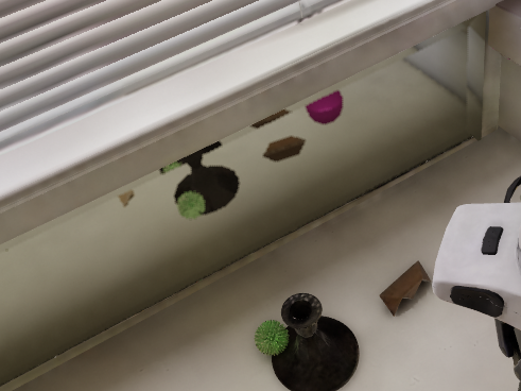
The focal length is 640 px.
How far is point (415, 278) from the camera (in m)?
0.715
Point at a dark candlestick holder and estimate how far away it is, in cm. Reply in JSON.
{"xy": [316, 364], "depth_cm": 66.6}
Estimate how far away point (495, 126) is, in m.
0.889
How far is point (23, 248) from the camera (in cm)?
62.7
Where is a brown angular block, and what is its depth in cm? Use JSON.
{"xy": [394, 298], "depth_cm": 70.4}
